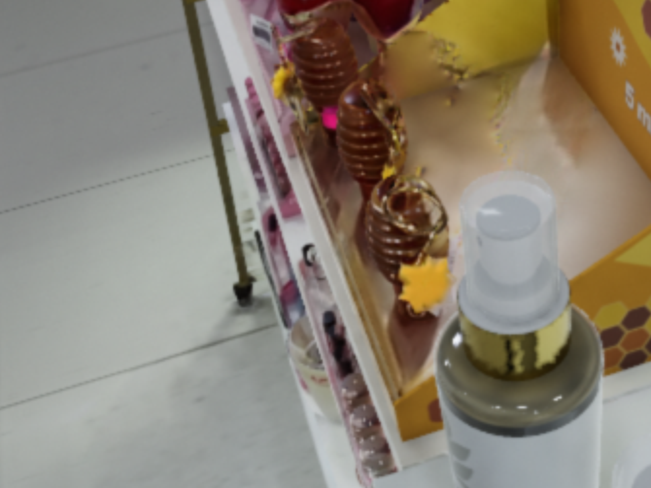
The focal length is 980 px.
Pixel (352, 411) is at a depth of 33.7 inches.
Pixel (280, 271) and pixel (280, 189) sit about 11.2 inches from each other.
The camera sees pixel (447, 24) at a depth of 18.4 inches.
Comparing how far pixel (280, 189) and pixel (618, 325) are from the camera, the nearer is pixel (618, 325).
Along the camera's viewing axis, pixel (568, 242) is 15.5 inches out.
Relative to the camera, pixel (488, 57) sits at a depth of 19.1 inches.
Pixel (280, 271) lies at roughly 56.1 inches from the camera.
